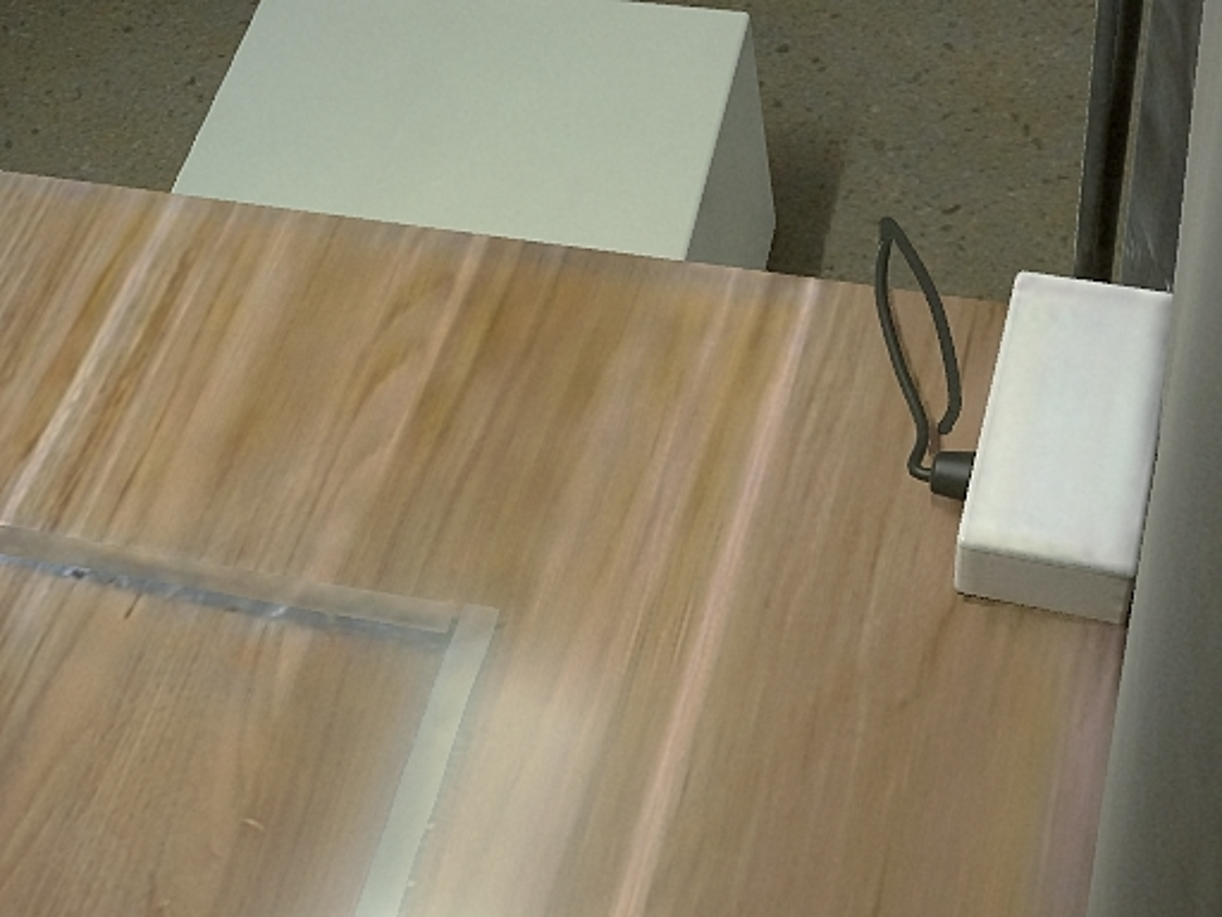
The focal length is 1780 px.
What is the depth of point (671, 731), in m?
0.73
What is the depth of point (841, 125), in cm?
205.8
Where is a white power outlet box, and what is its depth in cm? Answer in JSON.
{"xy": [1025, 543], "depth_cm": 69.9}
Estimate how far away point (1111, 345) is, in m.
0.74
